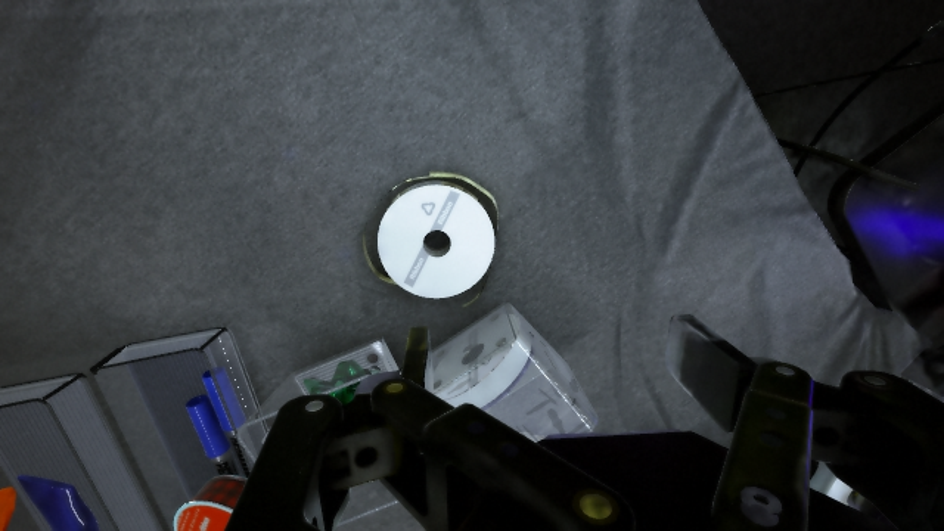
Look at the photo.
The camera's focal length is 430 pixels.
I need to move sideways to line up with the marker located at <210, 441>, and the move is 222 mm to the left.
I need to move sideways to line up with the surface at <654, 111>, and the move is 111 mm to the right.
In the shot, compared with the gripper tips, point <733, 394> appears lower.
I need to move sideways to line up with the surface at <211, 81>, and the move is 190 mm to the left.
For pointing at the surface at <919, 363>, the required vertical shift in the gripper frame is down.
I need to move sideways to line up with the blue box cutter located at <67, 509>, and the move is 306 mm to the left.
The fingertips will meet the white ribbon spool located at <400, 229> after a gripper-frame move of 72 mm to the left, 11 mm up and 145 mm forward.
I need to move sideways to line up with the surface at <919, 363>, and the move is 377 mm to the right.
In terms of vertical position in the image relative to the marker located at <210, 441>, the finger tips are further up.
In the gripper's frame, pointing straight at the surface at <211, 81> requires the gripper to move up.
